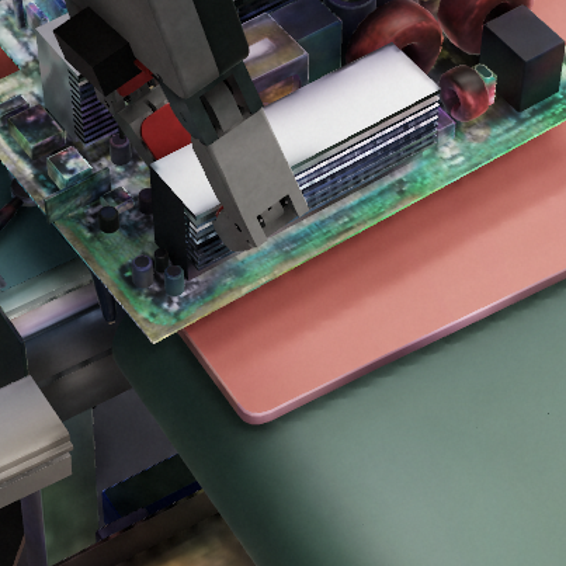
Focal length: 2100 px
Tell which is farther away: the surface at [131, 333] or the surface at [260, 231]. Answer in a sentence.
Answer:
Between the surface at [131, 333] and the surface at [260, 231], the more distant from the lens is the surface at [131, 333].
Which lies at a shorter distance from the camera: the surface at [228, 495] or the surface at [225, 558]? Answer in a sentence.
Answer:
Of the surface at [228, 495] and the surface at [225, 558], the lower depth value goes to the surface at [228, 495].
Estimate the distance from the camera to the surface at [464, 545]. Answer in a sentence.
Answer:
Along the camera's viewing axis, the surface at [464, 545] is 1.19 m out.
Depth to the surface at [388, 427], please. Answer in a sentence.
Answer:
The z-distance from the camera to the surface at [388, 427] is 1.23 m.
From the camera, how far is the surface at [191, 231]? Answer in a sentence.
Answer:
The scene depth at the surface at [191, 231] is 1.18 m.
